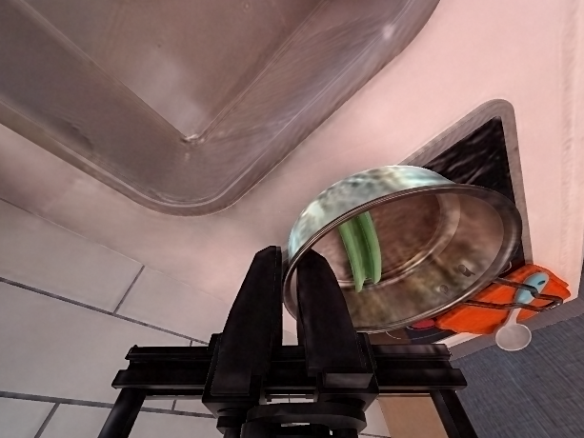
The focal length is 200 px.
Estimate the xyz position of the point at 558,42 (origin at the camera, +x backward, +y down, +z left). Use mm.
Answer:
(-95, -82, -124)

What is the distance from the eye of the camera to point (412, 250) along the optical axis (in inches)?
4.77

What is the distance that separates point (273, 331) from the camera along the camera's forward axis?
0.063 m

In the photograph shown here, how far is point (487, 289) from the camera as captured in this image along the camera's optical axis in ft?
0.674

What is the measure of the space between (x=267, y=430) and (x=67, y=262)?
139mm

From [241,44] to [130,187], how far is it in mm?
112

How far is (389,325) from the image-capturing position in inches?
4.67

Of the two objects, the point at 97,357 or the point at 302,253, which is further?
the point at 97,357

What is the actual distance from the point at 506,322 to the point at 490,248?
0.790 ft

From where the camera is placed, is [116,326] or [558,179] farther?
[558,179]

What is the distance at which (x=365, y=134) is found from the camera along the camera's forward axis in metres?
0.109

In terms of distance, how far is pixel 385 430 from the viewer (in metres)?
0.259

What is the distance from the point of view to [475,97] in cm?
10.5

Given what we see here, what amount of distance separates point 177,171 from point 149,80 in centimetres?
6.6

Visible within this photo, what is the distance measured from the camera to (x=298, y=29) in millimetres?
129

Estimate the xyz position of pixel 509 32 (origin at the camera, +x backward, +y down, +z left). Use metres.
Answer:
(-0.090, -0.083, -0.096)
